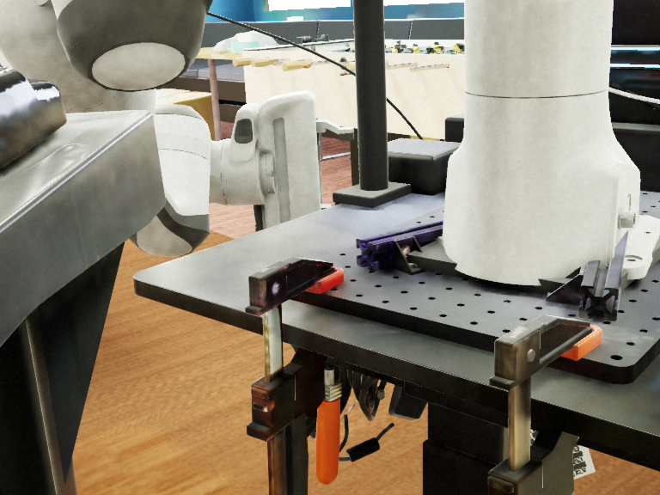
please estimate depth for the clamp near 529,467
Roughly 48.9 cm

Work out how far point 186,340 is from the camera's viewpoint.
Roughly 264.4 cm

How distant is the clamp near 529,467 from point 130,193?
Roughly 28.9 cm

